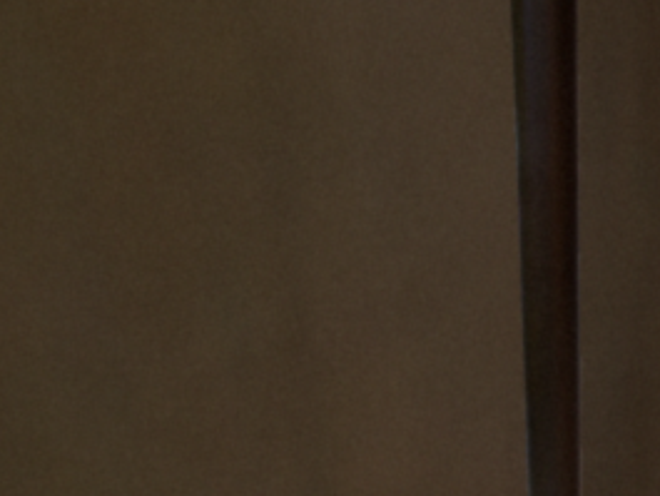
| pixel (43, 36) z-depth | 16.0 inches. |
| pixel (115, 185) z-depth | 17.3 inches. |
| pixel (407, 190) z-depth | 20.8 inches. |
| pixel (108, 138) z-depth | 17.0 inches. |
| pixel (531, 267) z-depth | 11.0 inches. |
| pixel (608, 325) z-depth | 25.6 inches. |
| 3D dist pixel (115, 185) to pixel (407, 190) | 6.0 inches. |
